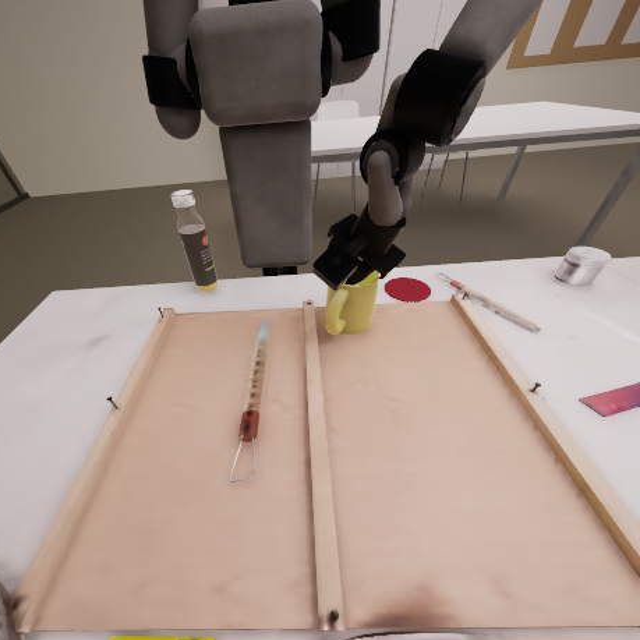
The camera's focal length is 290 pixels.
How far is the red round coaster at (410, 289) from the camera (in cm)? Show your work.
Physical size ≈ 8.7 cm
Opposite edges: (385, 290), (430, 290)
Size in pixels = 430 - 385 = 45 px
Distance = focal length · physical size / size in pixels = 290 · 8.7 / 45 = 56.1 cm
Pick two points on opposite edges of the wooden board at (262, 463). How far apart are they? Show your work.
Physical size ≈ 56.4 cm
Opposite edges: (82, 466), (590, 458)
Size in pixels = √((590 - 82)² + (466 - 458)²) = 508 px
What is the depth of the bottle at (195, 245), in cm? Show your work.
Physical size ≈ 16.5 cm
Opposite edges: (186, 207), (207, 292)
Size in pixels = √((207 - 186)² + (292 - 207)²) = 88 px
Distance = focal length · physical size / size in pixels = 290 · 16.5 / 88 = 54.4 cm
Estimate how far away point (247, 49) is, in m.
0.429
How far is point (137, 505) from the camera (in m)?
0.321
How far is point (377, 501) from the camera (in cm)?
30.7
